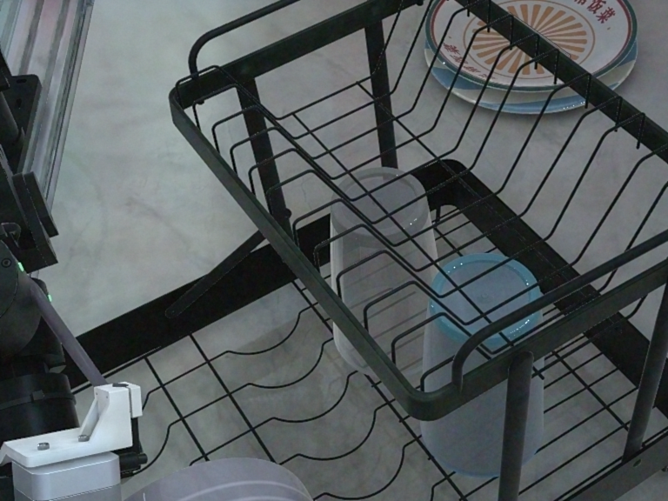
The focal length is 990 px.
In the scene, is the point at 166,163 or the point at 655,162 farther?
the point at 166,163

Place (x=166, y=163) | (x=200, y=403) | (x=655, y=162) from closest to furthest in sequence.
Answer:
(x=200, y=403), (x=655, y=162), (x=166, y=163)

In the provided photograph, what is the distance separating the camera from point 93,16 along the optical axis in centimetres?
108.4

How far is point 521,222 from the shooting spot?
28.68 inches

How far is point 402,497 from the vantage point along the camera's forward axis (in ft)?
2.20

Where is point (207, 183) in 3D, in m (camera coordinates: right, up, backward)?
(-0.114, 0.061, -0.892)

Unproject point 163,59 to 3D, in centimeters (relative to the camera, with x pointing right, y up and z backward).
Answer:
(-17.6, 19.7, -102.0)

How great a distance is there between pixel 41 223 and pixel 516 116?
0.48 metres

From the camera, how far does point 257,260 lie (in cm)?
73.7

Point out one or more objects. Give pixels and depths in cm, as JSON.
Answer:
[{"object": "black dish rack", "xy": [122, 342], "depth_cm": 71.8}]

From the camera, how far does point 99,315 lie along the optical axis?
0.80 meters

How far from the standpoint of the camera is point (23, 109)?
37.38 inches

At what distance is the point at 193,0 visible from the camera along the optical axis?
3.561ft

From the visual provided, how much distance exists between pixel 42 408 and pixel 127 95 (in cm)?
51.9

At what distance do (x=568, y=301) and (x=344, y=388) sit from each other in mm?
176

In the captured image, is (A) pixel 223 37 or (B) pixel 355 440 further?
(A) pixel 223 37

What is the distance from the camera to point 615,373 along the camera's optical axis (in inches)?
28.29

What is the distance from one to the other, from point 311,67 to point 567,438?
0.47m
